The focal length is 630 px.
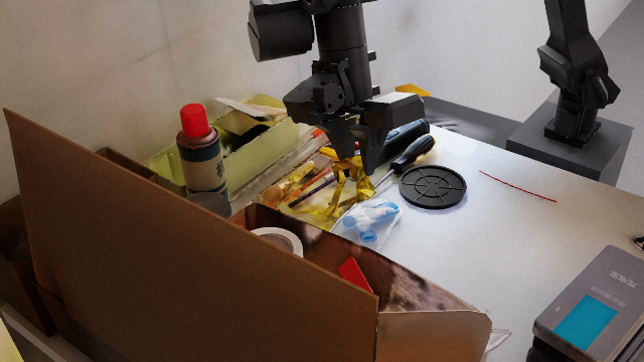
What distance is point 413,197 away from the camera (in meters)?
0.827

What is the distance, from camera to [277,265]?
0.337 metres

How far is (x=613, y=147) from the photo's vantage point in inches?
35.86

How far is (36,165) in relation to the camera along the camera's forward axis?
0.467 m

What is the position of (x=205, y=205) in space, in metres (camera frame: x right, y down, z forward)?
(-0.132, 0.028, 0.711)

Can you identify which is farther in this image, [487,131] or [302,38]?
[487,131]

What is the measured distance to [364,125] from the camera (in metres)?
0.718

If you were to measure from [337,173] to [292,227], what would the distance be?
0.366ft

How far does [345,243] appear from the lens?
0.666 meters

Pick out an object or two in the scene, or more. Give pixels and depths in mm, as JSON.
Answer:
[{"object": "screwdriver", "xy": [412, 151], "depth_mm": 879}, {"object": "spray can", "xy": [203, 169], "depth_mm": 716}, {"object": "black round lid", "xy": [445, 192], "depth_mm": 833}, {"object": "crumpled yellow strip", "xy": [332, 210], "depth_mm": 792}]

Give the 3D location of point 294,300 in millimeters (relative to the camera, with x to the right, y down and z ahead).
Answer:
(-15, 65, 342)

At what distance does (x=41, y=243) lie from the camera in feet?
1.778

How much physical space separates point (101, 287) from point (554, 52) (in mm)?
653

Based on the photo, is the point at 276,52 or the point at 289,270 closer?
the point at 289,270

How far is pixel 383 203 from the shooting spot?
0.806 meters

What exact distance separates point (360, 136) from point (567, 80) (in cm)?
31.7

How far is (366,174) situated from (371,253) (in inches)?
5.41

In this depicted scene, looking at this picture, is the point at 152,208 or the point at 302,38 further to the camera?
the point at 302,38
